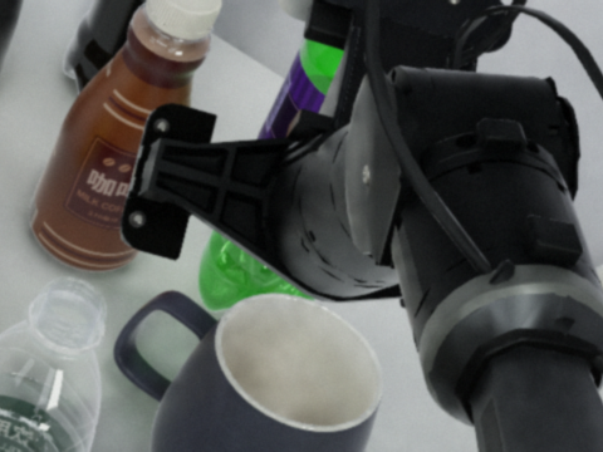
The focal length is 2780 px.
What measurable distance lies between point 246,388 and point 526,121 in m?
0.46

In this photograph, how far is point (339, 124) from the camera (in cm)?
95.4

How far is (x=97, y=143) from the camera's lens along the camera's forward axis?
1267 millimetres

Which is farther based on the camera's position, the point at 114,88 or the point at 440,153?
the point at 114,88

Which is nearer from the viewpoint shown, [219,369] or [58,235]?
[219,369]

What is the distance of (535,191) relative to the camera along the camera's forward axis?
0.81 m

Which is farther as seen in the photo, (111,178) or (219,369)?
(111,178)

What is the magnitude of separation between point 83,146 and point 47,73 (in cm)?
15.2

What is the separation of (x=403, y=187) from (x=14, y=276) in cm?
51.3

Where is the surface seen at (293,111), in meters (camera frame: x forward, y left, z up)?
(1.247, 0.004, 0.052)

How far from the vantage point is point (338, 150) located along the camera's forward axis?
2.988ft

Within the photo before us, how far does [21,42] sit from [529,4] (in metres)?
0.26

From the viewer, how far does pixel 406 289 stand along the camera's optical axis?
2.667ft

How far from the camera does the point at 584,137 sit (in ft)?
4.66

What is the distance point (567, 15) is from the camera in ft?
4.56

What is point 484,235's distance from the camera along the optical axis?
79.4 cm

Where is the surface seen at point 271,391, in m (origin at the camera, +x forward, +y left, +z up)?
(1.281, 0.014, -0.076)

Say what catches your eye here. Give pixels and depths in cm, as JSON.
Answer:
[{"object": "dark grey mug", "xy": [308, 367], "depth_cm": 126.4}]
